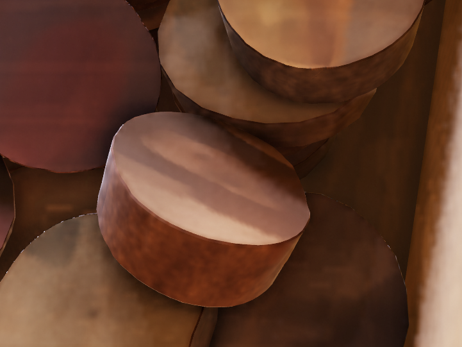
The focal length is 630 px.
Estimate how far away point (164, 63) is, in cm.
17.6
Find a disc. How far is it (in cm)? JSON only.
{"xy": [41, 111], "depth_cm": 16.5}
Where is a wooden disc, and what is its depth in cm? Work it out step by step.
Location: (182, 171)
Endpoints: (106, 164), (289, 255)
Apparent size = sqrt((289 - 106)**2 + (255 - 164)**2) = 204 px
Physical size ~ 4.6 cm
Distance from the camera = focal length * physical size / apparent size = 630 * 4.6 / 204 = 14.2 cm
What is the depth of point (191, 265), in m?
0.133
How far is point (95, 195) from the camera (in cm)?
18.3
